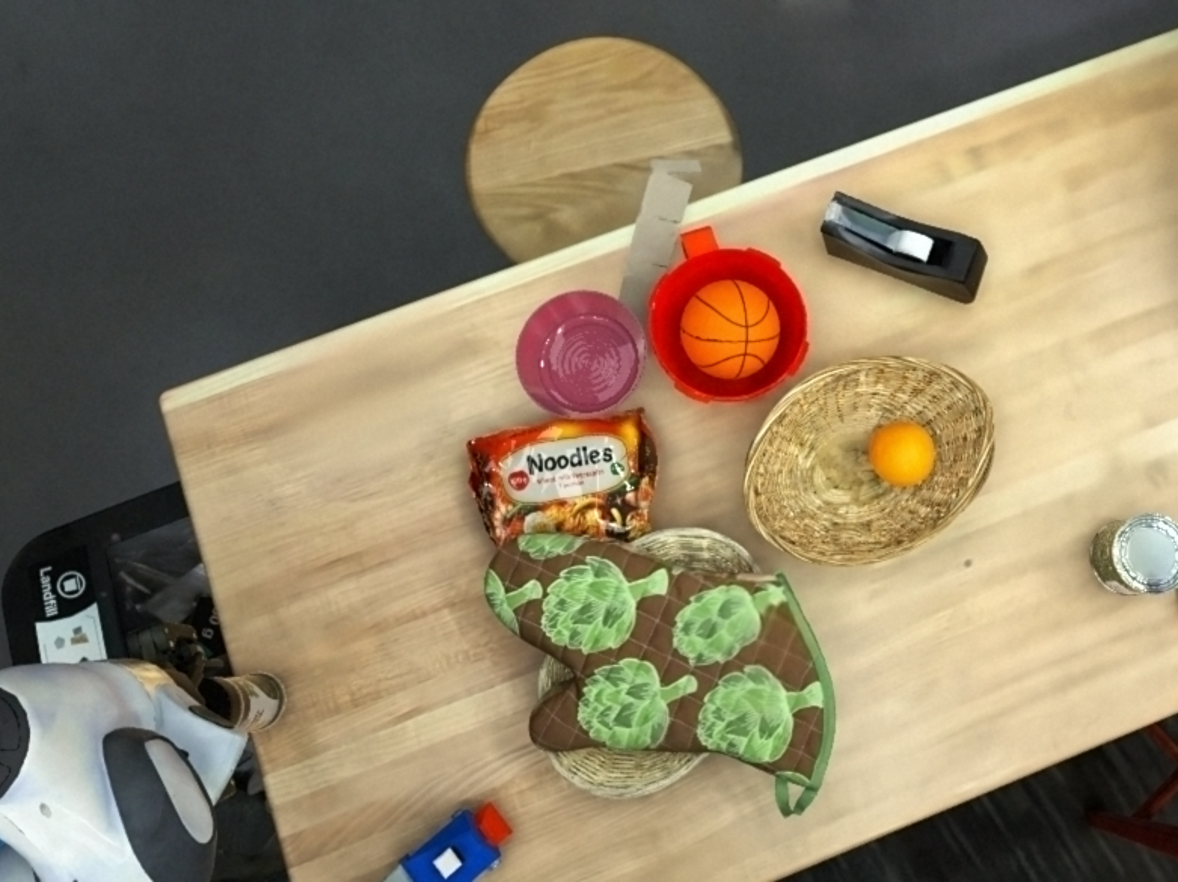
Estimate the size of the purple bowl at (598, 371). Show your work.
Actual span ≈ 11.7 cm
Opposite edges: (516, 354), (646, 354)
Apparent span = 646 - 516 = 130 px
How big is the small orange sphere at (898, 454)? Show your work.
Actual span ≈ 5.8 cm
Opposite edges: (869, 454), (935, 454)
Apparent span = 935 - 869 = 66 px
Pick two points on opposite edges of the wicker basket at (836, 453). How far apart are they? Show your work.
Actual span ≈ 19.0 cm
Opposite edges: (761, 425), (972, 495)
Apparent span = √((972 - 761)² + (495 - 425)²) = 222 px
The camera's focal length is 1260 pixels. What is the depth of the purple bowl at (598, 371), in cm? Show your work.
Depth = focal length · actual span / apparent span = 1260 · 11.7 / 130 = 113.4 cm
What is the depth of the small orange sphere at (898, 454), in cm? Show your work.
Depth = focal length · actual span / apparent span = 1260 · 5.8 / 66 = 110.7 cm
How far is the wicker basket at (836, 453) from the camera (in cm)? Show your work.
Depth = focal length · actual span / apparent span = 1260 · 19.0 / 222 = 107.8 cm
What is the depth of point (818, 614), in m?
1.12
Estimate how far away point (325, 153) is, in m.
2.28
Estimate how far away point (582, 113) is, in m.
1.59
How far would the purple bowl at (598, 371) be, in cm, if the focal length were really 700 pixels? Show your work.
Depth = focal length · actual span / apparent span = 700 · 11.7 / 130 = 63.0 cm
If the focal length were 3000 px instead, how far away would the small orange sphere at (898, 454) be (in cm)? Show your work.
Depth = focal length · actual span / apparent span = 3000 · 5.8 / 66 = 263.6 cm
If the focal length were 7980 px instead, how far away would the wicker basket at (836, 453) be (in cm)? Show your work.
Depth = focal length · actual span / apparent span = 7980 · 19.0 / 222 = 683.0 cm
